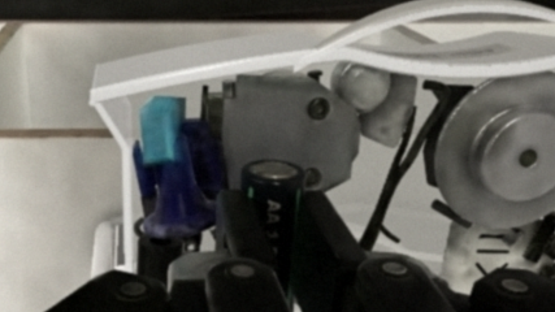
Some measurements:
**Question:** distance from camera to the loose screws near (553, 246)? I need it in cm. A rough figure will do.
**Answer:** 22 cm

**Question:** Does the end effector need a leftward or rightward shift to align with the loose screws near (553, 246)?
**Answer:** right

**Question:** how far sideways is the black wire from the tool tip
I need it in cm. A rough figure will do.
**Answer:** right by 5 cm

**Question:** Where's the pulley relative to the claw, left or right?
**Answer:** right

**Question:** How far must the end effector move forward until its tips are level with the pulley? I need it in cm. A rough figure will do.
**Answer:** 3 cm

